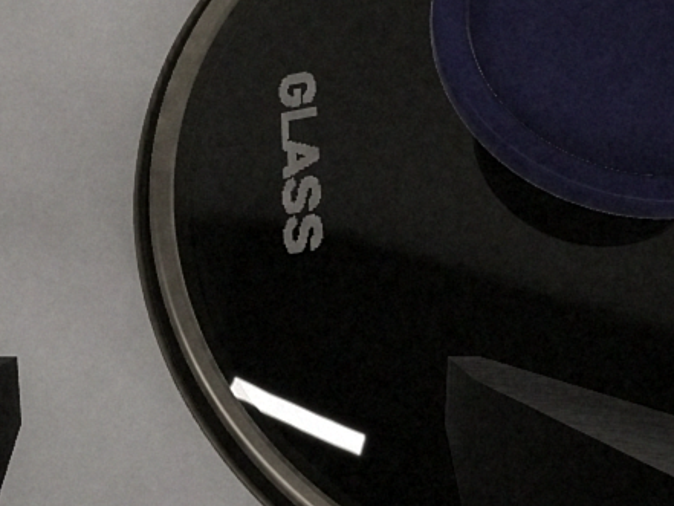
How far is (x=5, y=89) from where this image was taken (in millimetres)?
307

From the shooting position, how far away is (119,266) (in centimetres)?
28.5

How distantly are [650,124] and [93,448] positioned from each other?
0.182 metres

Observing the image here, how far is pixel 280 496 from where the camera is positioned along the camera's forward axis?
17.8 cm

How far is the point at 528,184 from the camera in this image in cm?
17.0

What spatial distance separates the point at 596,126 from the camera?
5.59 inches

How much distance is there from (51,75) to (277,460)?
186mm

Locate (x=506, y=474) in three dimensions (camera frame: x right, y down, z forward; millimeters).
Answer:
(15, 20, 91)

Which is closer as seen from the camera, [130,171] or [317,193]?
[317,193]

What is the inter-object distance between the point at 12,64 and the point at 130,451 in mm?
133

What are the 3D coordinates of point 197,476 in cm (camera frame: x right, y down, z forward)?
(-3.8, 6.1, 26.4)

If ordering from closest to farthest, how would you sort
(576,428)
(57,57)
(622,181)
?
(576,428), (622,181), (57,57)

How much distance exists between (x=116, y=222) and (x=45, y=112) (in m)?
0.046

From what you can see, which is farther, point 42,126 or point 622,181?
point 42,126

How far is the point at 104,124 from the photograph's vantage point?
30.1cm

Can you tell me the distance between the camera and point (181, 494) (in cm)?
26.2

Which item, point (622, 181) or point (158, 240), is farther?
point (158, 240)

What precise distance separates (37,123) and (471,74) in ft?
0.650

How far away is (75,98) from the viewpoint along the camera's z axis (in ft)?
1.000

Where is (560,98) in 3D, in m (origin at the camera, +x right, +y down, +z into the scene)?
(0.032, -0.022, 0.144)

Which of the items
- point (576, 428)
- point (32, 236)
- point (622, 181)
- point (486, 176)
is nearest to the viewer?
point (576, 428)

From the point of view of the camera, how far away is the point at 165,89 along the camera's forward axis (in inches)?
8.06

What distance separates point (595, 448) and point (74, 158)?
0.819 feet
